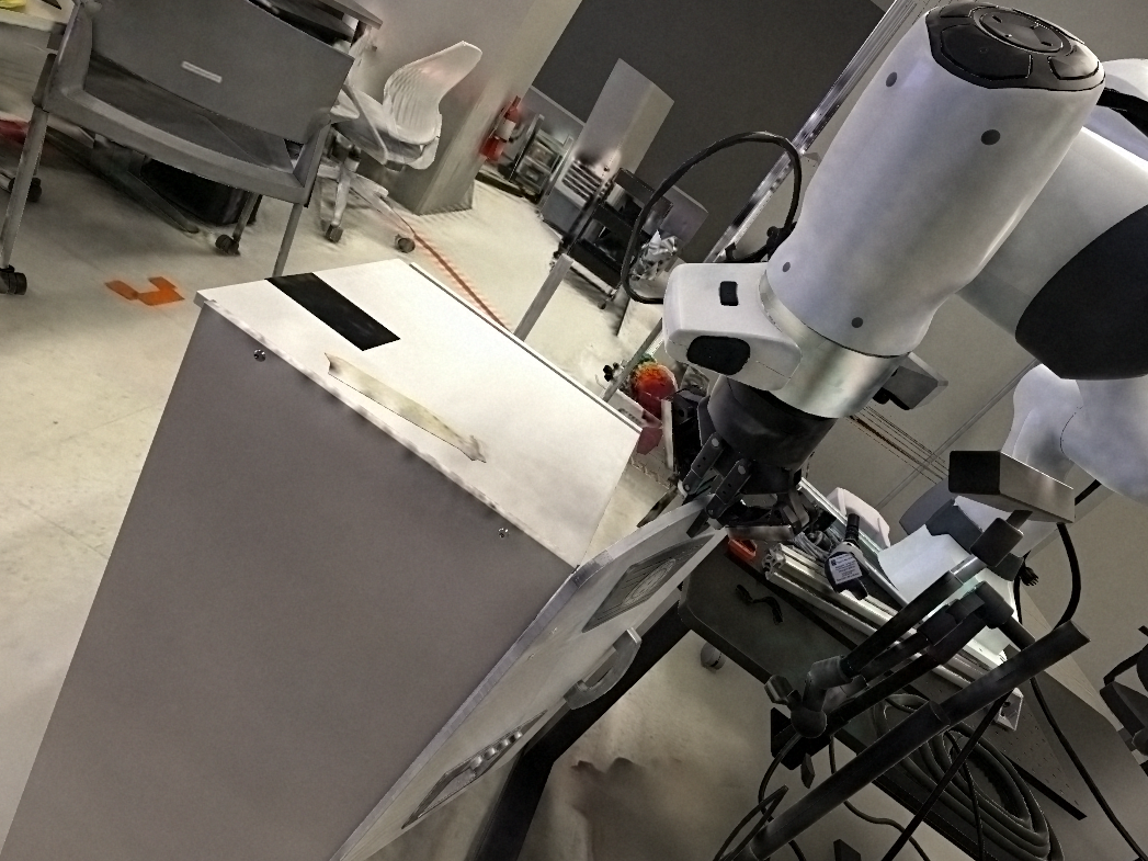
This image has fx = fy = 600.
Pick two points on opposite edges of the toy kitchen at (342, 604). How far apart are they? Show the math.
Physical span ≈ 30.8 cm
Endpoints: (120, 527), (499, 660)
Apparent span = sqrt((499 - 120)^2 + (660 - 527)^2) = 402 px
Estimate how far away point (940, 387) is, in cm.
37.7
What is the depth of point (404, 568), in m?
0.418
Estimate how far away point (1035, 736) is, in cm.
91.4
